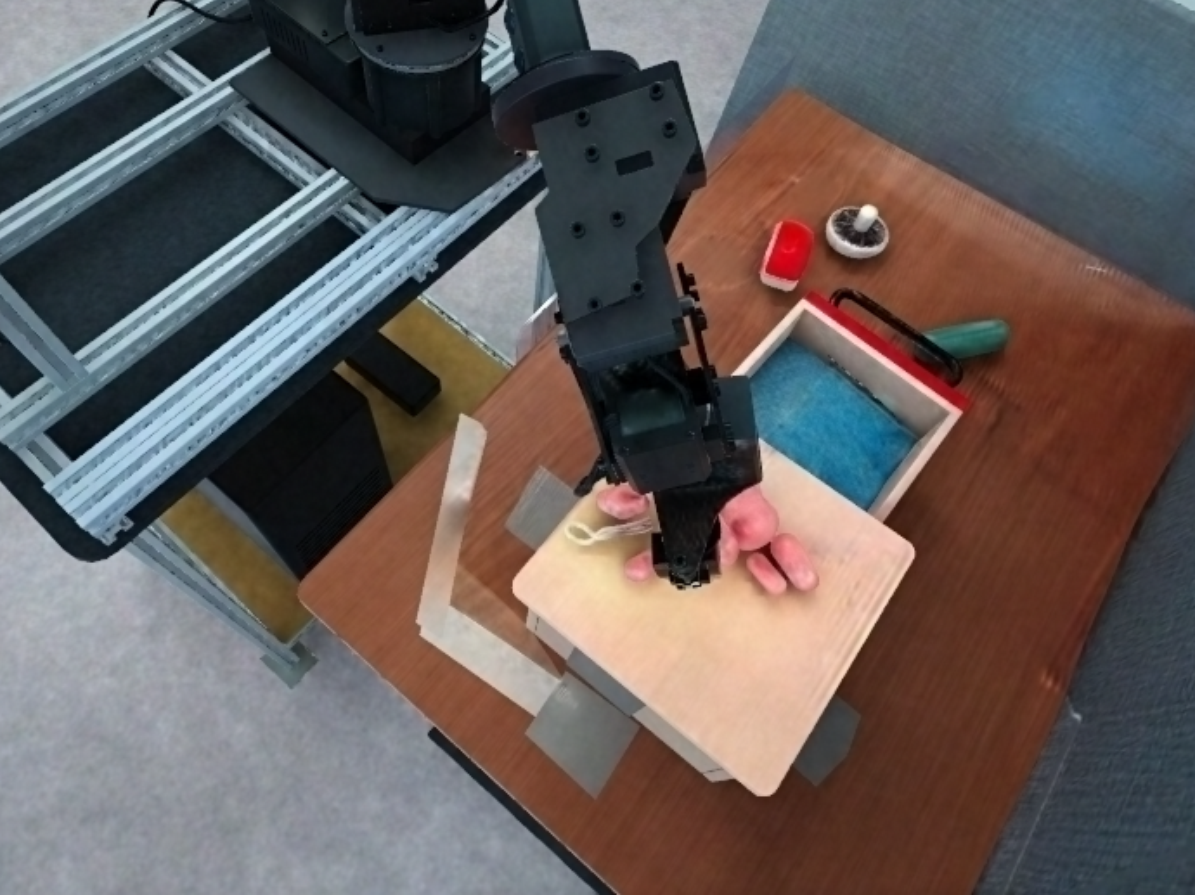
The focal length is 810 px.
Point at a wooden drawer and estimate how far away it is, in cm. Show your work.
Location: (913, 399)
Edge pixels: (784, 318), (931, 454)
Size in pixels = √((931 - 784)² + (454 - 318)²) = 200 px
Physical size ≈ 11.8 cm
Distance from the camera = focal length × physical size / size in pixels = 810 × 11.8 / 200 = 47.8 cm
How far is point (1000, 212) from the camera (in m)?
0.681
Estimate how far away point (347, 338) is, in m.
0.598
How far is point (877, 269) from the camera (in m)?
0.644
